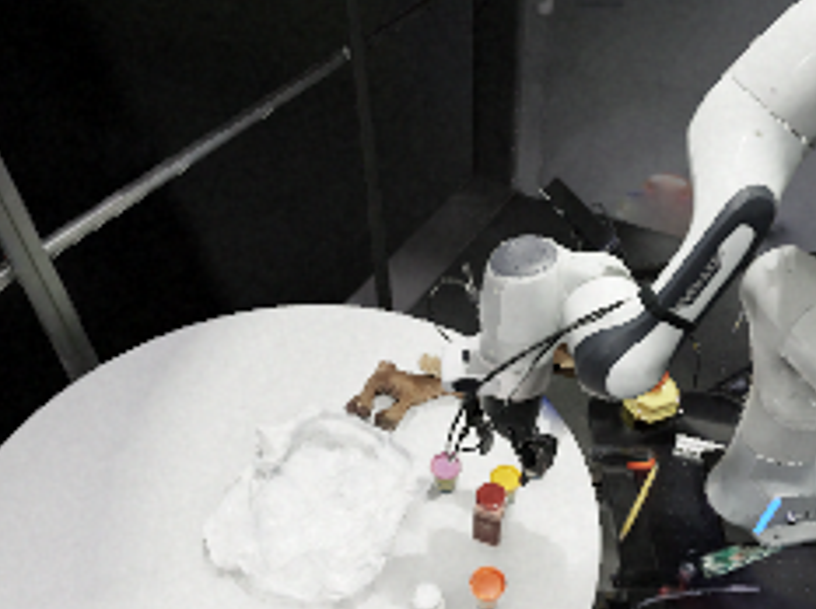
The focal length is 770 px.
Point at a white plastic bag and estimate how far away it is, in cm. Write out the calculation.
Pixel: (316, 467)
Endpoints: (266, 601), (363, 420)
Span in pixels = sqrt((363 - 266)^2 + (601 - 420)^2) = 205 px
Actual span: about 32.2 cm
Distance = focal length * actual span / span in pixels = 770 * 32.2 / 205 = 120.9 cm
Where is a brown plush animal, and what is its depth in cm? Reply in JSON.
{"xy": [386, 383], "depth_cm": 133.2}
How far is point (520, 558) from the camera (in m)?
1.143
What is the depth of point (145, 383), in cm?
138.5
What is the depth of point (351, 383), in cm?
139.2
